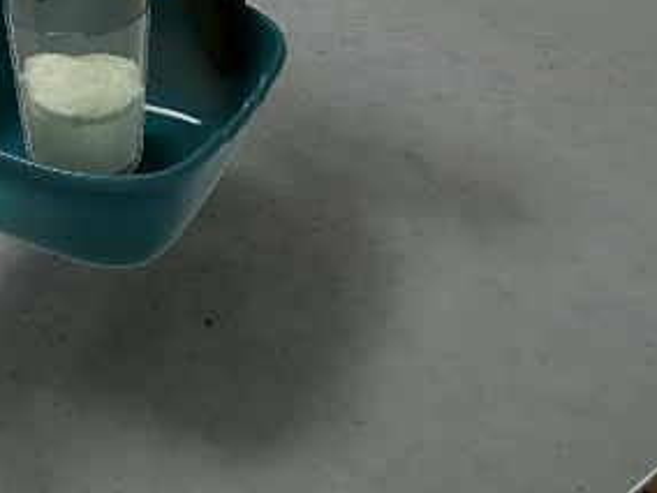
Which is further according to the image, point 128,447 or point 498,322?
point 498,322

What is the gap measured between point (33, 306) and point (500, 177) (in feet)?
1.109

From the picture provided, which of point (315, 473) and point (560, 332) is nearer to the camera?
point (315, 473)

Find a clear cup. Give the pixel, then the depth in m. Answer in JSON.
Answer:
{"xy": [70, 119], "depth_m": 0.668}

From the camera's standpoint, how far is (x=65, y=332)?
72.1cm

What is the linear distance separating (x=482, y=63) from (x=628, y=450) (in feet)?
1.238

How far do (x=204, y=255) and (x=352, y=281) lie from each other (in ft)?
0.314

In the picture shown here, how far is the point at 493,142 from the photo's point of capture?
0.893m

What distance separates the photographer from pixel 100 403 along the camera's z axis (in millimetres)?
684

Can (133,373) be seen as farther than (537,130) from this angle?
No

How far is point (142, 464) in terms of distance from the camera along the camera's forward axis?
0.657 metres

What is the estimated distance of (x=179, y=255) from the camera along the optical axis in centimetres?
77.7

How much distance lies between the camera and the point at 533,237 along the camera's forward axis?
819 millimetres

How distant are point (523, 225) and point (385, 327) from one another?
14.0 cm

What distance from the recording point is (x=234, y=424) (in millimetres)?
682

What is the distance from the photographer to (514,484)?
0.670m

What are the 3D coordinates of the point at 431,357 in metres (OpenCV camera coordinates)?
(0.060, 0.065, 0.732)

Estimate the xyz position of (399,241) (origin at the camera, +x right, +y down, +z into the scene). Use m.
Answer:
(0.046, -0.003, 0.805)
